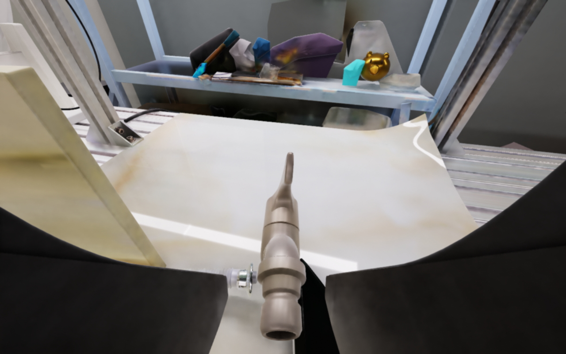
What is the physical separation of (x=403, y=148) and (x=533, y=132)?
5.388 feet

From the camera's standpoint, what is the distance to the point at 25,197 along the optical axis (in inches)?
4.87

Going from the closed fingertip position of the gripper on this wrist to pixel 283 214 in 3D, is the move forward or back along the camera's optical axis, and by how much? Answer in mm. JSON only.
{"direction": "forward", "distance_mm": 56}

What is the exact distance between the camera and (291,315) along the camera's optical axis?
7.9cm

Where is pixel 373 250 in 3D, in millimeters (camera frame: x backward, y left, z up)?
(-209, -91, -74)

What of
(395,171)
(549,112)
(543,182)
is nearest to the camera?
(543,182)

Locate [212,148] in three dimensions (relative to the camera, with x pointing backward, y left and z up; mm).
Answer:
(-351, 120, 47)

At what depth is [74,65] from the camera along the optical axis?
280 mm

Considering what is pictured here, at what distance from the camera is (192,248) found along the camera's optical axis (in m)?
0.206

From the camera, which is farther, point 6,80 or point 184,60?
point 184,60

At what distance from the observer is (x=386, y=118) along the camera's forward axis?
1270mm

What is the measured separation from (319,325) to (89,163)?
0.569 feet

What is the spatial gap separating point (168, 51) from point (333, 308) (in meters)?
1.977

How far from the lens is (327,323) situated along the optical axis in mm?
143

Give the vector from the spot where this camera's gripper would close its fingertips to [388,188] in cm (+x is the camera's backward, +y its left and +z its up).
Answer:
(-18.9, -14.6, 3.3)

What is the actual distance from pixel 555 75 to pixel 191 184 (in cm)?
184.4

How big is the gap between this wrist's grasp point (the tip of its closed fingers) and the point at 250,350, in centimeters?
9.4

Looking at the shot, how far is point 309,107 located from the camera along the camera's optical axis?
158.1 cm

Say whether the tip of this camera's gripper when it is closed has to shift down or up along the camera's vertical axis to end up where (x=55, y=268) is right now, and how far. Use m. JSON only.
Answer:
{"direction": "up", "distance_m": 0.037}

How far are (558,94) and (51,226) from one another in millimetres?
2009

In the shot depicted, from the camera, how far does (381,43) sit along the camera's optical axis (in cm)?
103.6

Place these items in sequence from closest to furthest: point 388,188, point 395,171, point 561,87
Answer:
point 388,188 < point 395,171 < point 561,87

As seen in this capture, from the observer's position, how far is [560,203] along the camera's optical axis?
1.7 centimetres

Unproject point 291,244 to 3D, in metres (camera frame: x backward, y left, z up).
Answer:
(-0.105, -0.004, -0.034)

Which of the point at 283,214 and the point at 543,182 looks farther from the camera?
the point at 283,214

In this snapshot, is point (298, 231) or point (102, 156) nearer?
point (298, 231)

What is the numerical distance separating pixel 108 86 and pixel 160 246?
4.605 ft
